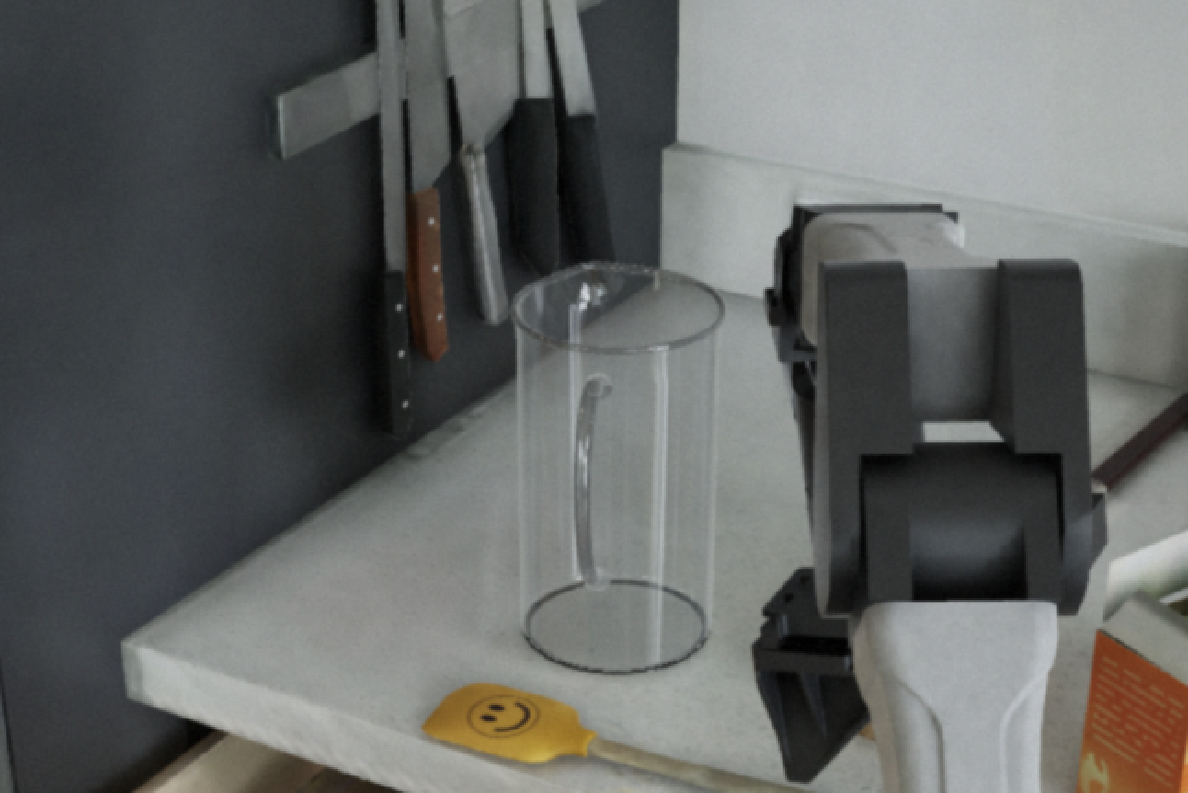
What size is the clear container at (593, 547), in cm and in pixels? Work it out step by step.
Real span ≈ 22.6 cm
Edges: (618, 264), (618, 675)
Span in the image = 675 − 264 = 411 px
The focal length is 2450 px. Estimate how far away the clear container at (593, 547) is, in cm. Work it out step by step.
Depth = focal length × real span / span in the image = 2450 × 22.6 / 411 = 134.7 cm
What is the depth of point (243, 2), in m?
1.336
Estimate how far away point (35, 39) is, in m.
1.206
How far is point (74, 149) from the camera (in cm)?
125.2
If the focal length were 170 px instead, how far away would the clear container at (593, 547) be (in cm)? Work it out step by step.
Depth = focal length × real span / span in the image = 170 × 22.6 / 411 = 9.3 cm
